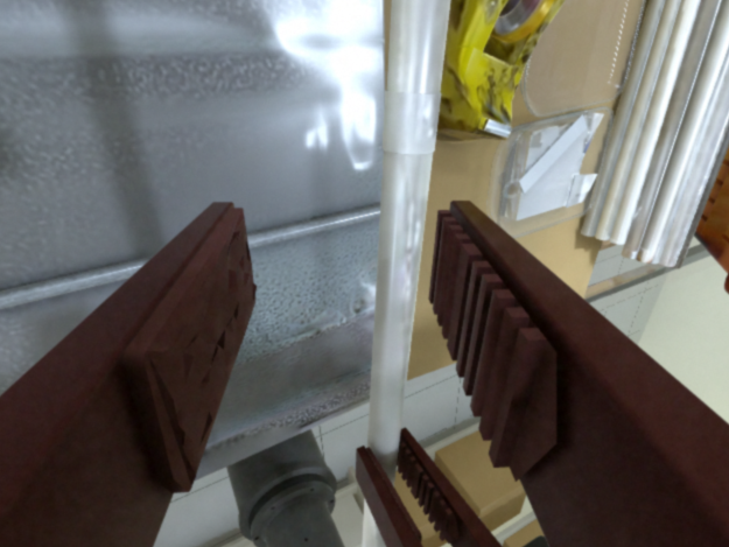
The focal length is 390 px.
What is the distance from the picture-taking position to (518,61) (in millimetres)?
264

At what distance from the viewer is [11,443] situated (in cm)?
2.6

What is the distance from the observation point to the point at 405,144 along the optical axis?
11.0 centimetres

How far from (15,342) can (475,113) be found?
0.313 metres

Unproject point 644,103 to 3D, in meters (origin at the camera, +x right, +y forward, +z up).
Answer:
(0.265, 0.370, 0.161)

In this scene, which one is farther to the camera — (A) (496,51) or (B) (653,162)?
(B) (653,162)

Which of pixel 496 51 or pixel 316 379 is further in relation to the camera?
pixel 316 379

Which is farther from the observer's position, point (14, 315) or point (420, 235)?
point (14, 315)

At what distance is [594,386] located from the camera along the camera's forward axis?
3.4cm

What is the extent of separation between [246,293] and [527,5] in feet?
0.848

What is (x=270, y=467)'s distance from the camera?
60.0cm

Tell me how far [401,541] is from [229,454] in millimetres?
249

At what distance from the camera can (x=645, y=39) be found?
35.4cm

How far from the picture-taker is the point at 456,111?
262 mm

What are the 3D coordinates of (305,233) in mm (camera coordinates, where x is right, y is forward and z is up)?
(-42, 276, 28)

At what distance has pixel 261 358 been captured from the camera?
12.40 inches

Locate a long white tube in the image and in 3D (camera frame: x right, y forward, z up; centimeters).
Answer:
(411, 140), at (1.3, 10.9, 3.7)

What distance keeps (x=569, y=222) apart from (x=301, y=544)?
0.537m

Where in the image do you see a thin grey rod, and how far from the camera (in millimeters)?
(119,274), 230 millimeters
